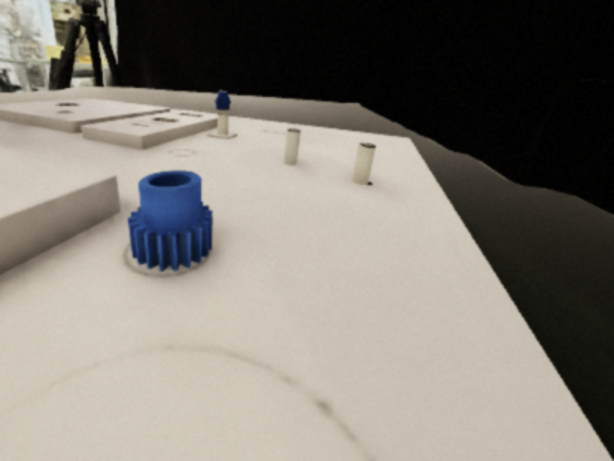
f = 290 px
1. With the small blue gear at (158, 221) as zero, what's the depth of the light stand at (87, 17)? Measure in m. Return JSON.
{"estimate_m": 0.468}
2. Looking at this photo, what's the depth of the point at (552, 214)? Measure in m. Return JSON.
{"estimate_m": 0.145}
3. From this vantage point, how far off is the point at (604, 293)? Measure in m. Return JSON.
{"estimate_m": 0.105}
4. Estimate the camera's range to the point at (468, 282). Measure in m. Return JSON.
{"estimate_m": 0.088}
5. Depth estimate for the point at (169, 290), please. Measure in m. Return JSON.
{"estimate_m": 0.062}
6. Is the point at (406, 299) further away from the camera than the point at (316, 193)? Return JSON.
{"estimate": false}
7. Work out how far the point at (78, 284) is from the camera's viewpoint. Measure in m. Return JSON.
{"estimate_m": 0.057}
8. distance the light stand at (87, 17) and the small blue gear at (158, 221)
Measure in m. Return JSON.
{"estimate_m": 0.870}
